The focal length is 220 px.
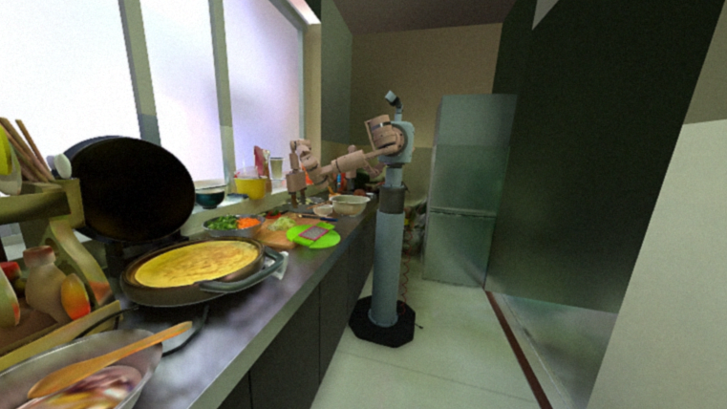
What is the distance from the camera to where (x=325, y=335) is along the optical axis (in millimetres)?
1061

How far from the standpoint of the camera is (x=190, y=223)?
0.925 metres

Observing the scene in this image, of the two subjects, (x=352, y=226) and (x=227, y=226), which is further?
(x=352, y=226)

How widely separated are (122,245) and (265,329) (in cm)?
54.3

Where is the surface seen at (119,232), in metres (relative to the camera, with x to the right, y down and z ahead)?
(-0.702, 0.081, 0.639)

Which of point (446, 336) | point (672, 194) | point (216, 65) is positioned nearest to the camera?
point (672, 194)

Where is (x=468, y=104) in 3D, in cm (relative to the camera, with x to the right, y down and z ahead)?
(82.3, -78.2, 174.6)

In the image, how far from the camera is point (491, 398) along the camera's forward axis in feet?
3.603

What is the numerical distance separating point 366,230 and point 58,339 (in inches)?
57.68

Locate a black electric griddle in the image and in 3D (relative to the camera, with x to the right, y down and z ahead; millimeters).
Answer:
(152, 213), at (-685, 30, 721)

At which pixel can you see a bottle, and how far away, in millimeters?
(44, 281), 420 millimeters

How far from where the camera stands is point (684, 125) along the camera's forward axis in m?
0.589

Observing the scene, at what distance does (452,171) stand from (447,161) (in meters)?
0.090

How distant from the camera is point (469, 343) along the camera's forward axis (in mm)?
1423

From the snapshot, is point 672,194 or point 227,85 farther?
point 227,85

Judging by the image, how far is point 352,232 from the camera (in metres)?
1.215

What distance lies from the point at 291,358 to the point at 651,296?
43.08 inches

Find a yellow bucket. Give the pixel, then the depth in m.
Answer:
[256, 185], 1.234 m

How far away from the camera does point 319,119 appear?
79.00 inches

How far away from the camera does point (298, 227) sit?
1105 mm
